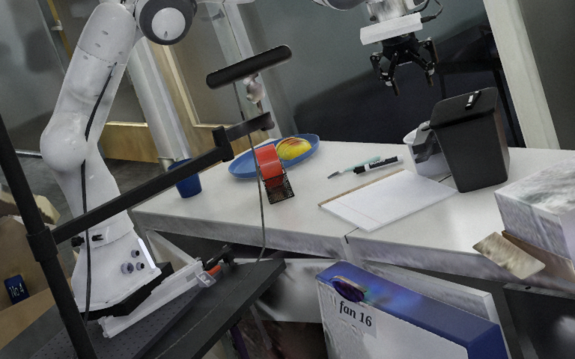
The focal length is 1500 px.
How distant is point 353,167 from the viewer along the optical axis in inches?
139.36

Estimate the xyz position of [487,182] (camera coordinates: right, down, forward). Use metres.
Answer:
(0.413, 0.005, 3.092)

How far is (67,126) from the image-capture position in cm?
304.0

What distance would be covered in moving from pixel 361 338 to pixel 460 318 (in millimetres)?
326

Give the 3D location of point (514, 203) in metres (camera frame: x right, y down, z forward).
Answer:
(0.394, 0.042, 2.597)

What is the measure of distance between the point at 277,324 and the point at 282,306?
5.9 centimetres

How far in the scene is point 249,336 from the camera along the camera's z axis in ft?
11.372

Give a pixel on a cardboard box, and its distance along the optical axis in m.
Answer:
(525, 260), 2.548 m

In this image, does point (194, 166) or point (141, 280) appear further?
point (141, 280)

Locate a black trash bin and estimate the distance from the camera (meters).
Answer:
[485, 136], 3.057 meters

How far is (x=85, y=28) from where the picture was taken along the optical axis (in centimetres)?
306.1

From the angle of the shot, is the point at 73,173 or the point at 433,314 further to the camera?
the point at 73,173

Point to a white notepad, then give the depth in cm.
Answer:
(388, 192), 326.6 cm

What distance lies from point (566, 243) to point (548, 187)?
0.518ft

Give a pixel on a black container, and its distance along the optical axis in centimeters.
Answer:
(458,112), 309.2 centimeters

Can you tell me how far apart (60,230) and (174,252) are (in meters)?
0.990

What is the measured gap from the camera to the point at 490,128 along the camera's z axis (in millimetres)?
3052

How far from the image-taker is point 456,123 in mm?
3051

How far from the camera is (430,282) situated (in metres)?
2.878

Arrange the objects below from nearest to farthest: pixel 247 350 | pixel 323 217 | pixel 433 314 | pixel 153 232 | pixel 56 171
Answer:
pixel 433 314, pixel 56 171, pixel 323 217, pixel 247 350, pixel 153 232

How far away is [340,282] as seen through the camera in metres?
2.912
